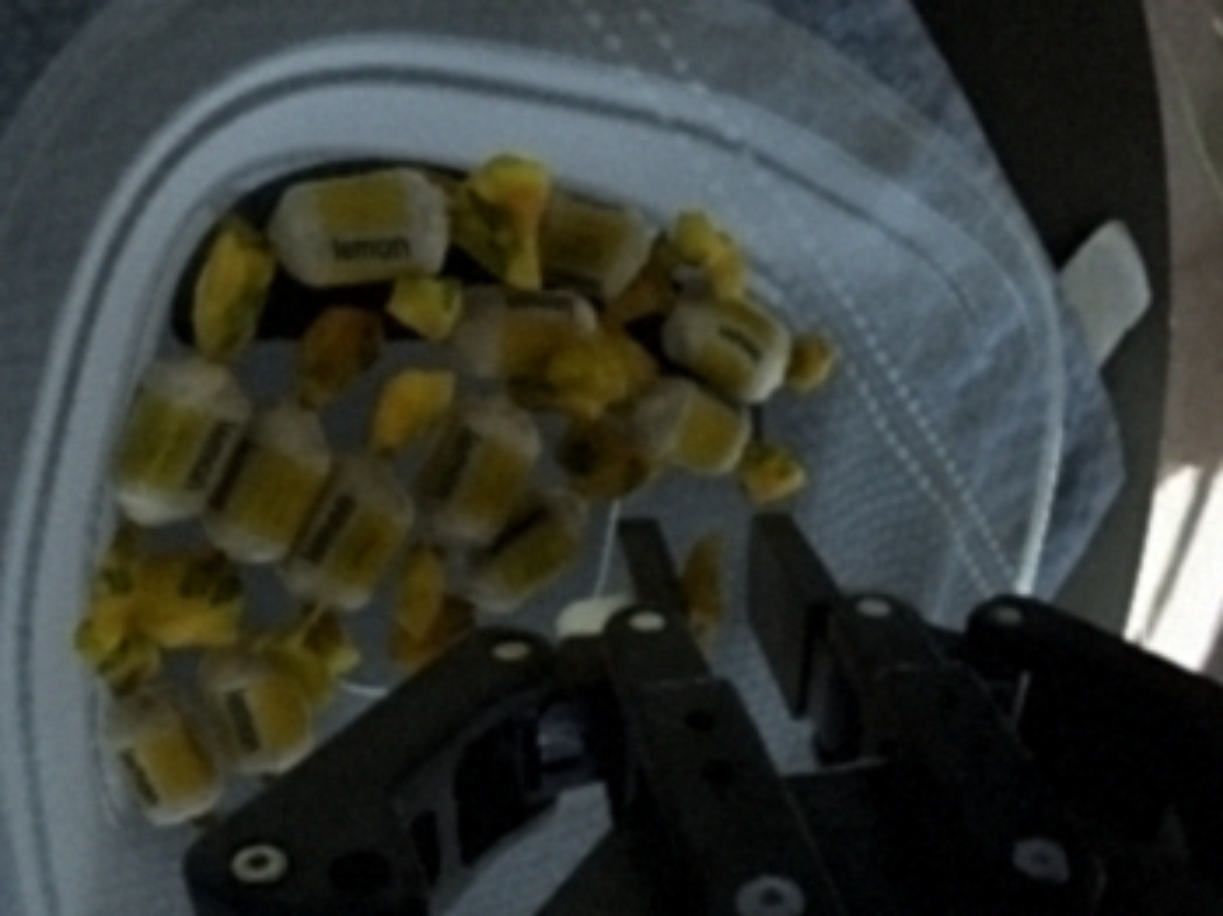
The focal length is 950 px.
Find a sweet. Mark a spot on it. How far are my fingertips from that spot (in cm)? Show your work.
Where the fingertips would meet: at (699, 563), depth ≈ 17.1 cm
Sweet: at (483, 431), depth ≈ 14.5 cm
Forward = object depth - fingertip depth = 14.5 - 17.1 = -2.6 cm
Right of the fingertips ≈ -3.9 cm
Down from the fingertips ≈ -2.4 cm
Straight-line distance = sqrt(forward^2 + right^2 + down^2) = sqrt((-2.6)^2 + (-3.9)^2 + (-2.4)^2) = 5.3 cm
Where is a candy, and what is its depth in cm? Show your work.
Location: (501, 222)
Opposite edges: (220, 217), (537, 222)
Size in pixels = sqrt((537 - 220)^2 + (222 - 217)^2) = 317 px
Real size ≈ 4.7 cm
Distance from the camera = focal length * real size / size in pixels = 950 * 4.7 / 317 = 14.1 cm
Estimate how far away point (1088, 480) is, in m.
0.226
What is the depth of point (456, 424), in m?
0.147
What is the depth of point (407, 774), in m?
0.096
